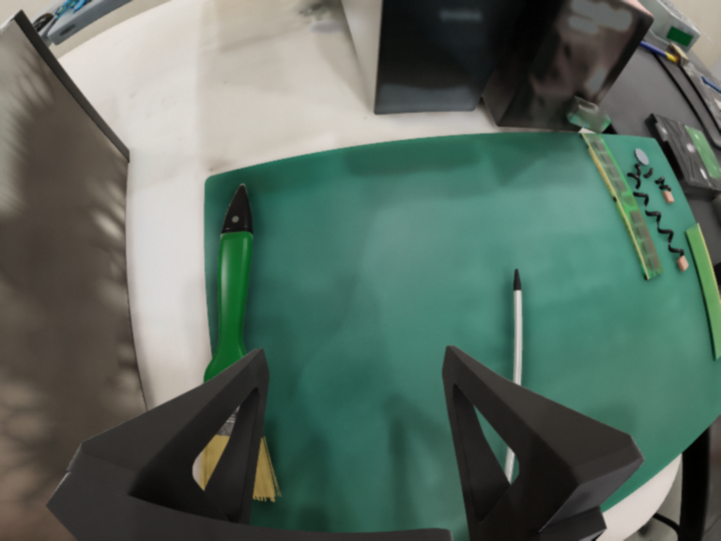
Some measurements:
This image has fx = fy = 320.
Operator: Give me the depth of the black coiled cable located at [681, 261]. (Unit: centimeters)
Robot: 19.0cm
Operator: Between the hard drive located at [697, 157] and the green handled brush located at [228, 313], which is at greater depth?
Robot: the hard drive
Operator: Pick the farther one: the surface at [52, 319] or the green ram stick located at [641, 242].
Robot: the green ram stick located at [641, 242]
Operator: Estimate the distance between the camera and the surface at [55, 193]. (Unit: centimeters)
Robot: 12.6cm
Operator: I want to know how far the surface at [710, 217] is from the camera. (Unit: centimeters)
Robot: 22.5cm
Operator: Which is more close to camera, the surface at [341, 530] or the surface at [475, 438]?
Robot: the surface at [475, 438]
Operator: Depth order question: does the surface at [223, 502] come after the surface at [269, 275] going away from the camera? Write 1 for yes and 0 for no.
Robot: 0
